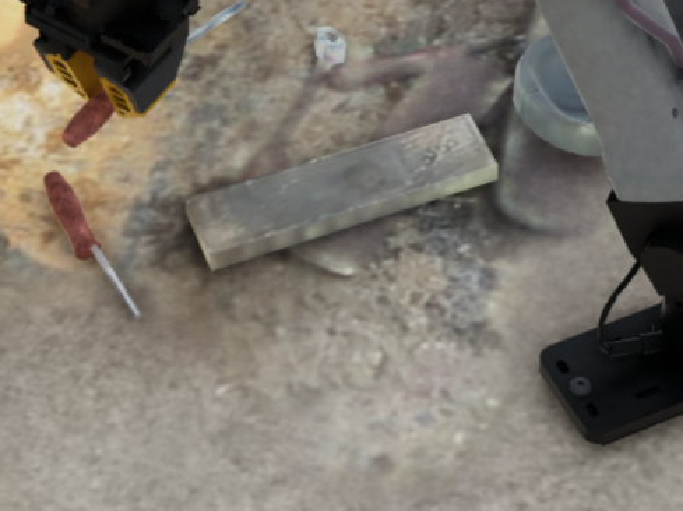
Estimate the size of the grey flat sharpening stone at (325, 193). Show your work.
Real size ≈ 19.4 cm
Edge pixels: (195, 235), (485, 143)
Apparent size = sqrt((485 - 195)^2 + (235 - 143)^2) = 304 px
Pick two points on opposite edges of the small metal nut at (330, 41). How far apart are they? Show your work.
Real size ≈ 2.5 cm
Edge pixels: (330, 26), (330, 63)
Apparent size = 63 - 26 = 37 px
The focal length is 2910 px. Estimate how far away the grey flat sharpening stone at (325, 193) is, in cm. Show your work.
Distance from the camera = focal length * real size / apparent size = 2910 * 19.4 / 304 = 185.7 cm
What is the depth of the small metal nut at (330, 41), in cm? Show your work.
Distance from the camera = focal length * real size / apparent size = 2910 * 2.5 / 37 = 196.6 cm
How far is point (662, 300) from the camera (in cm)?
171.5
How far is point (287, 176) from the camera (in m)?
1.802
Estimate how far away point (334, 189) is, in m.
1.795
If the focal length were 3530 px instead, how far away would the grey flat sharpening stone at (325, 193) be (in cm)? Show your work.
Distance from the camera = focal length * real size / apparent size = 3530 * 19.4 / 304 = 225.3 cm
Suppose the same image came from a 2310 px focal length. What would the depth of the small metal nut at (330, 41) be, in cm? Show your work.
Distance from the camera = focal length * real size / apparent size = 2310 * 2.5 / 37 = 156.1 cm
